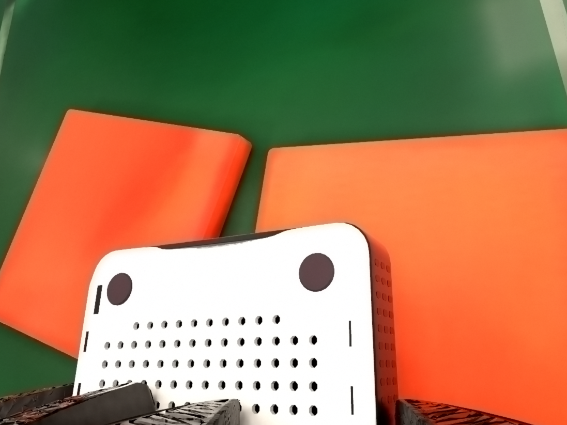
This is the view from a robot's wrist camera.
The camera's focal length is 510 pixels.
Q: How far the fingers are from pixel column 566, row 32?
A: 184 millimeters
Q: Does the white perforated square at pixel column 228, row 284 lie on the left-hand or right-hand side of the gripper?
A: left
Q: fingertips to the white perforated square, forward component along the approach axis only?
A: 13 millimeters
Q: What is the up/down distance the TCP must travel in the tool frame to align with the white perforated square?
A: up: 32 millimeters
Q: Determine how far the end effector tips are from pixel column 504, row 231.
A: 99 millimeters
